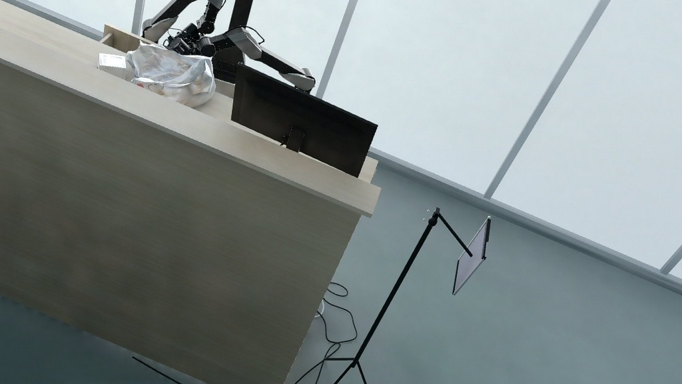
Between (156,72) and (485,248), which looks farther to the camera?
(156,72)

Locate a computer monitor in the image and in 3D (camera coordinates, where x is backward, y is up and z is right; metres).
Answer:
[299,109], at (-2.388, 0.270, -0.137)

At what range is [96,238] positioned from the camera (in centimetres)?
270.7

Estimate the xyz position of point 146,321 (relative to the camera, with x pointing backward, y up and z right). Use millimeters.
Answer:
(-2916, -517, -781)

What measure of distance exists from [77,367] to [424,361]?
1.581 metres

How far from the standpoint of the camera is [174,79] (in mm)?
2656

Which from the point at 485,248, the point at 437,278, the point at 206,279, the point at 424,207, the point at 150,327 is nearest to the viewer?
the point at 485,248

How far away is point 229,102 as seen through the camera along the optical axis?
2.843 metres

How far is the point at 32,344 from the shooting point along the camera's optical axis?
2.937 metres

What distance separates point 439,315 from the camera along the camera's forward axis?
3.776 m

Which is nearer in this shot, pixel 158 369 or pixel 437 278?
pixel 158 369

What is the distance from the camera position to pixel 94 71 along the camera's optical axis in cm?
242.1

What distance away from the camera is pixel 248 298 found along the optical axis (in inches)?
106.00

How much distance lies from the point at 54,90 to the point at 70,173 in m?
0.327

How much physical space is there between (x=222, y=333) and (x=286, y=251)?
0.556 metres

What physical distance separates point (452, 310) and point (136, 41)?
2069mm

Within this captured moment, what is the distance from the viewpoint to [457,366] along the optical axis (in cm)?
355.7

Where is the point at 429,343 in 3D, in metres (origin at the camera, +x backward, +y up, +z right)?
(-3.611, -0.749, 0.438)
